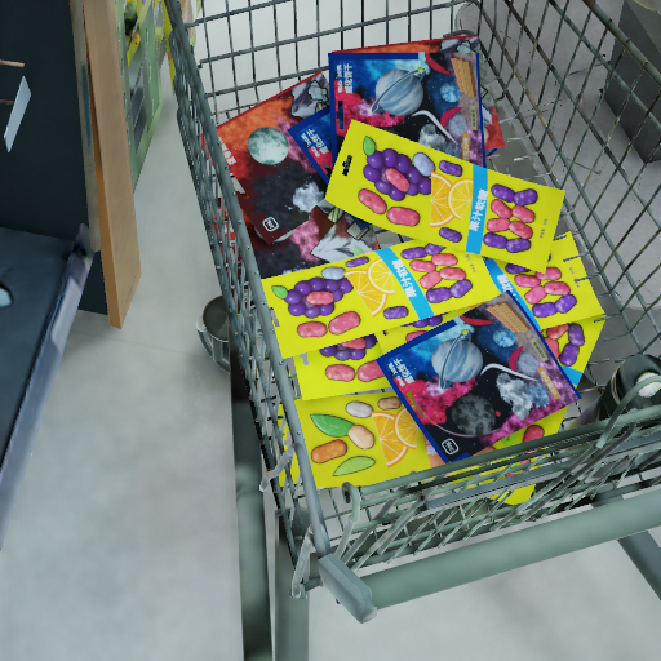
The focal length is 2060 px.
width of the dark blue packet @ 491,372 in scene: 0.16m
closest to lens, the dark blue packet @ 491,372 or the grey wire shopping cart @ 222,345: The dark blue packet
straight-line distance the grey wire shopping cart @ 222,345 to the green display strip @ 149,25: 0.40m
